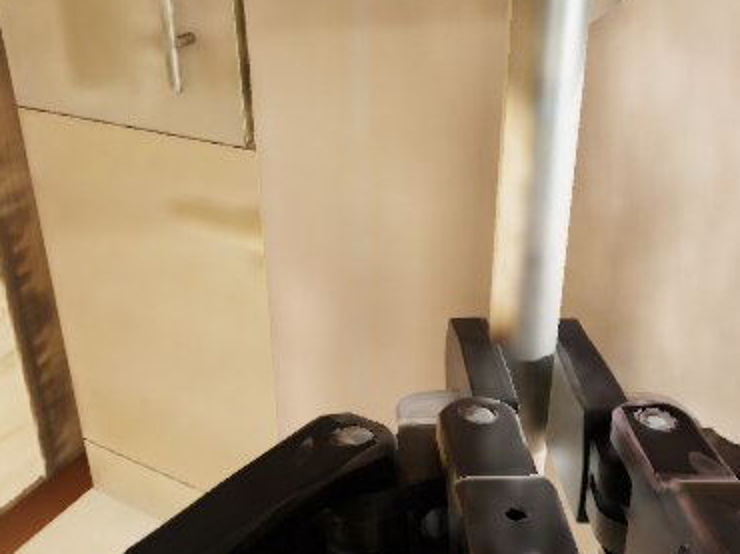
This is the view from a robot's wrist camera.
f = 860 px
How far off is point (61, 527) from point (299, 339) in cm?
89.2 centimeters
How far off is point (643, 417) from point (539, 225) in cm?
3.4 centimeters
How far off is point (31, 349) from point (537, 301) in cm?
104.9 centimeters
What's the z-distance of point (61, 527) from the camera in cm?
100.0 centimeters
